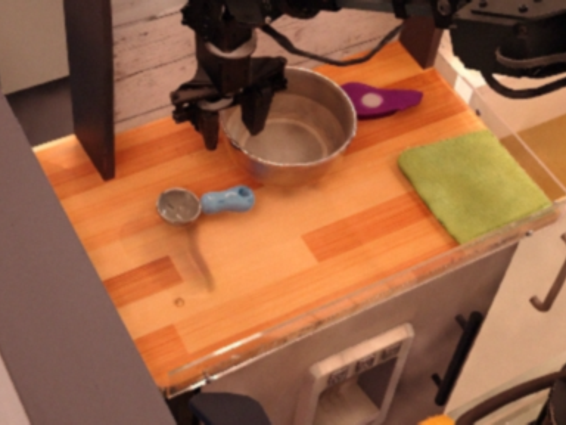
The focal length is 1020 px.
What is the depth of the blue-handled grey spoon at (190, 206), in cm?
84.1
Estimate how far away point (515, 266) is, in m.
1.043
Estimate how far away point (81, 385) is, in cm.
50.0
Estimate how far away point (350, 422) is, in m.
1.053
